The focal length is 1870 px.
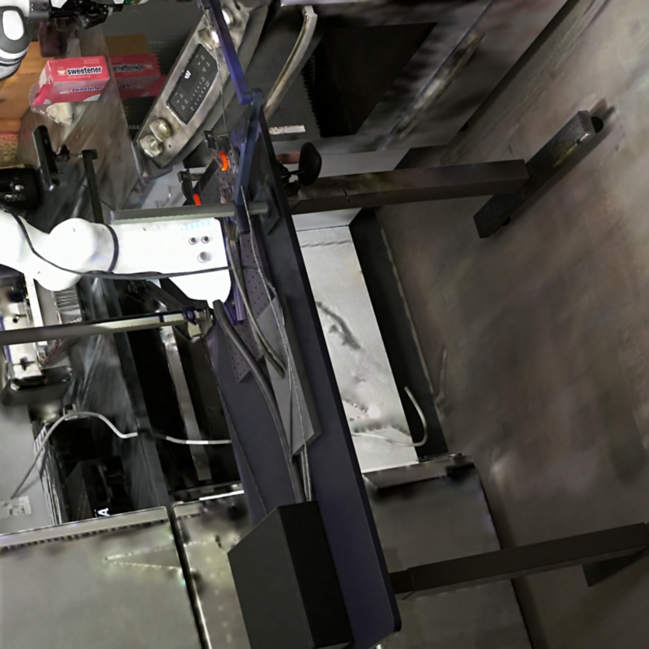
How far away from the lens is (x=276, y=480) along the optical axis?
4175 mm

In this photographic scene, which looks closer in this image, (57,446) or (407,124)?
(407,124)

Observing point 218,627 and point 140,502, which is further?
point 140,502

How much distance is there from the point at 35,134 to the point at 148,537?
1.072 metres

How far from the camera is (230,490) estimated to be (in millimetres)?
5058

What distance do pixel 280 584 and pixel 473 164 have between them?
3.913ft

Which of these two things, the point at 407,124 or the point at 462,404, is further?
the point at 462,404

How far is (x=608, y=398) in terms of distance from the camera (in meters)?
4.553

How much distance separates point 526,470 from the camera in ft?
16.247

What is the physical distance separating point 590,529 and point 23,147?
2.073 metres

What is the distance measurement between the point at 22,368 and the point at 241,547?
1.404 m

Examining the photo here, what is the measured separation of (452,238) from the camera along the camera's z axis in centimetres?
516.4

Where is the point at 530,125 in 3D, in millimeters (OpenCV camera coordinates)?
(518, -502, 4725)

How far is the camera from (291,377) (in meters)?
3.985

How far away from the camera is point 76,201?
5170 millimetres

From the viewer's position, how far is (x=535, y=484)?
4.919 meters

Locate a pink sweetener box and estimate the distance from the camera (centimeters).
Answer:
[94, 77], 477.3 centimeters

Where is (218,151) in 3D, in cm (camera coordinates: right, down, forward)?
(-23.7, -38.7, 420.6)
